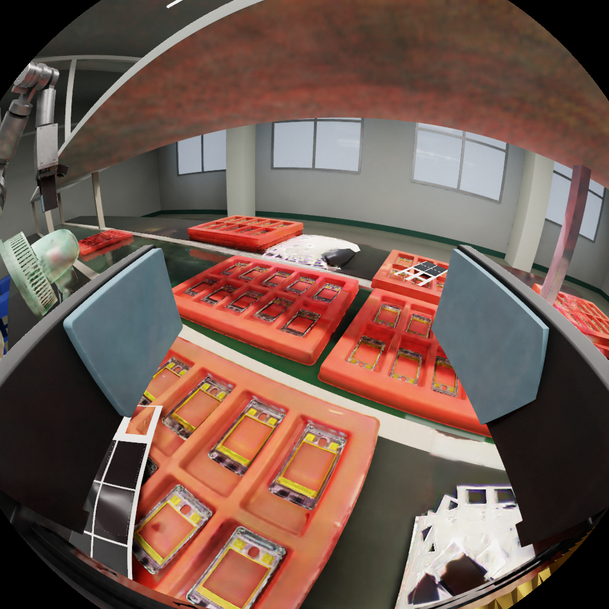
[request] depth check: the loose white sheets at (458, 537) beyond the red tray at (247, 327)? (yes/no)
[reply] No
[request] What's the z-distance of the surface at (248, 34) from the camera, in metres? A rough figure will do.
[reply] 0.15 m
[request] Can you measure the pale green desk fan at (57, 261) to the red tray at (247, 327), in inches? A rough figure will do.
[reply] 17 in
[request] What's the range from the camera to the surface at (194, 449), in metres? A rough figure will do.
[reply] 0.22 m
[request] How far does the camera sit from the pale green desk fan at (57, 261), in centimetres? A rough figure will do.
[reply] 33 cm
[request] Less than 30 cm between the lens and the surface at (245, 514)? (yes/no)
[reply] Yes
